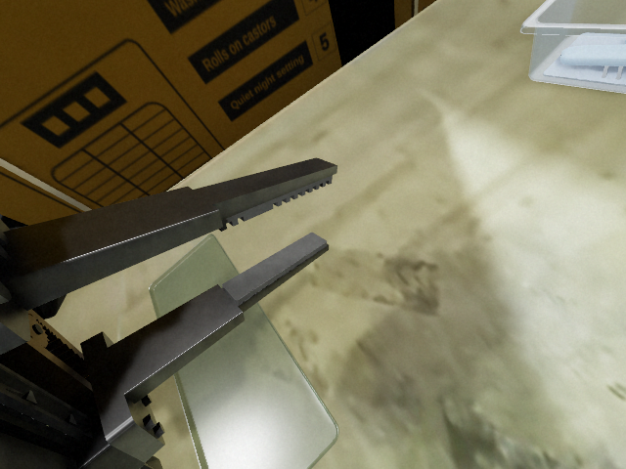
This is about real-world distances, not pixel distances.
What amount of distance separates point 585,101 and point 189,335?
424mm

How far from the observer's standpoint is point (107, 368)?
0.073 metres

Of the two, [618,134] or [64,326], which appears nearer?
[618,134]

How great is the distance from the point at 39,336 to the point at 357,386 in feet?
0.661

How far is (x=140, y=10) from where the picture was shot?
1.099ft

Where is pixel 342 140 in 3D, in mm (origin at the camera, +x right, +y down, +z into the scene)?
(45, -144, 356)

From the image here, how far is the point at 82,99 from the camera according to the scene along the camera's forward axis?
364 mm

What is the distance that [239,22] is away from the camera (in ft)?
1.300

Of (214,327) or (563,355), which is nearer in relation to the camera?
(214,327)

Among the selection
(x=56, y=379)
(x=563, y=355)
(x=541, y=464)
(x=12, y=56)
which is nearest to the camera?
(x=56, y=379)

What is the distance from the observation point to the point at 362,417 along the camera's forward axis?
0.186 metres

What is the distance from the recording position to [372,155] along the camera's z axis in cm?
32.0

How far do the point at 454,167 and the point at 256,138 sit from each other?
1.093ft

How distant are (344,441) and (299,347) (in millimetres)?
78

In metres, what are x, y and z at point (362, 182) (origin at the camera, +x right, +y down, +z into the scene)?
(0.064, -0.068, 0.303)

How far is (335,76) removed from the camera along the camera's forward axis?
17.83 inches

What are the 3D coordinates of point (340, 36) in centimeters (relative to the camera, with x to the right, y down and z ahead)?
(9.1, -64.5, 76.2)

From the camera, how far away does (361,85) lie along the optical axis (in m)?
0.410

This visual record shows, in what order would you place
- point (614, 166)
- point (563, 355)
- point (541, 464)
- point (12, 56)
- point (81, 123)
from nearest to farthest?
point (541, 464)
point (563, 355)
point (614, 166)
point (12, 56)
point (81, 123)

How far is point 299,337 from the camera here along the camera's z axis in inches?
9.16

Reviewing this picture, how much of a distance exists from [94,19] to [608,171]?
0.626 metres

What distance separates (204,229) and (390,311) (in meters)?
0.199

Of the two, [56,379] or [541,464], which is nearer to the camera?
[56,379]
